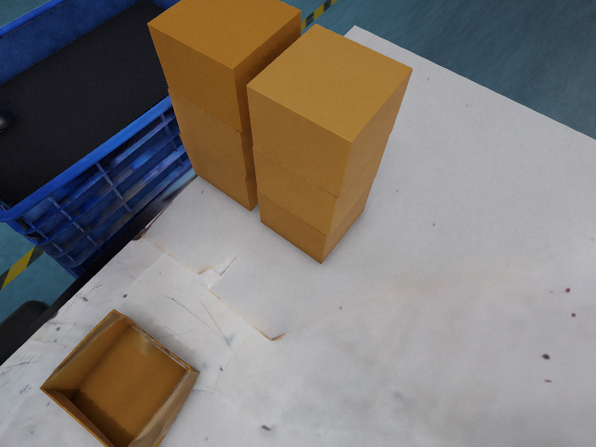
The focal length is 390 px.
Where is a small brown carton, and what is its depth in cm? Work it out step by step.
Position in the image: (107, 400)
Edges: (73, 348), (173, 425)
Apparent size = sqrt((173 - 73)^2 + (425 - 348)^2) = 126 px
True size ≈ 16.2 cm
Distance = focal length * true size / apparent size = 390 * 16.2 / 126 = 50.1 cm
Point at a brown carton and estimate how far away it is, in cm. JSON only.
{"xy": [278, 190], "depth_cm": 53.3}
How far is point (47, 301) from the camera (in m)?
1.476
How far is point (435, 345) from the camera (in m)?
0.575
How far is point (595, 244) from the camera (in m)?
0.662
